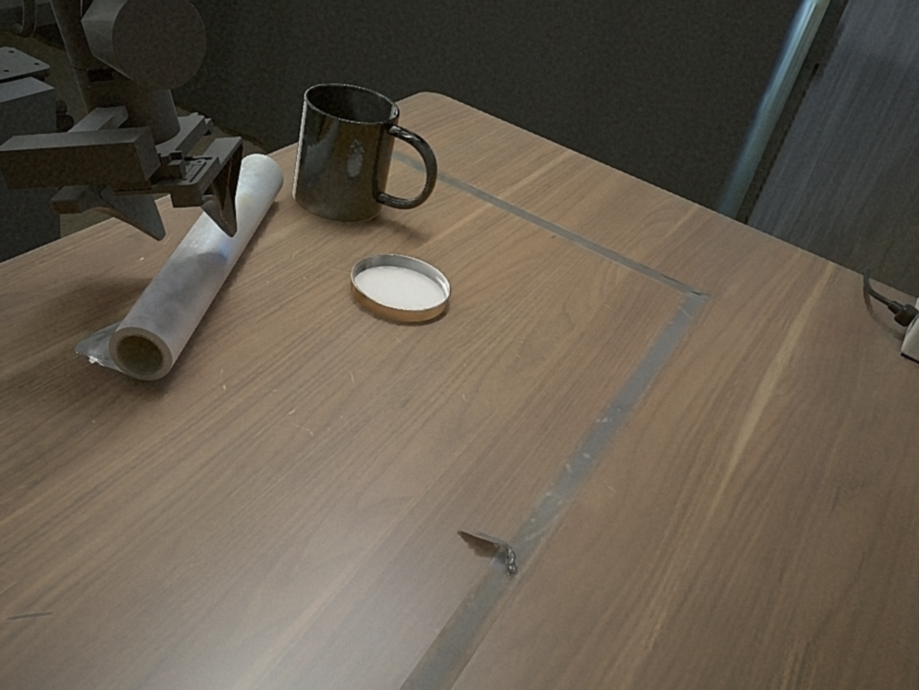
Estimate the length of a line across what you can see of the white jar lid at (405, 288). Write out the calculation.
Real span ≈ 8.9 cm
Opposite edges: (350, 278), (448, 297)
Span in pixels = √((448 - 350)² + (297 - 278)²) = 100 px
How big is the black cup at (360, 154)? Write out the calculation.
Real span ≈ 13.4 cm
Opposite edges: (298, 147), (436, 164)
Span in pixels = √((436 - 298)² + (164 - 147)²) = 139 px
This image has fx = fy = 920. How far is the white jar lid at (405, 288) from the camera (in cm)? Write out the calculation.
Depth = focal length × real span / span in pixels = 920 × 8.9 / 100 = 81.9 cm
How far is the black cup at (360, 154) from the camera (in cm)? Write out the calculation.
Depth = focal length × real span / span in pixels = 920 × 13.4 / 139 = 88.7 cm
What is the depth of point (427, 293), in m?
0.828
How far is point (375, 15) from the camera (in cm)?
251.4
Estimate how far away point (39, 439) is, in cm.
59.2
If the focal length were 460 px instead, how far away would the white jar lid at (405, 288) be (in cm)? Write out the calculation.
Depth = focal length × real span / span in pixels = 460 × 8.9 / 100 = 40.9 cm
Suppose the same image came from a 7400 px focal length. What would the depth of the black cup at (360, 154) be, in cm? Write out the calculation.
Depth = focal length × real span / span in pixels = 7400 × 13.4 / 139 = 713.4 cm
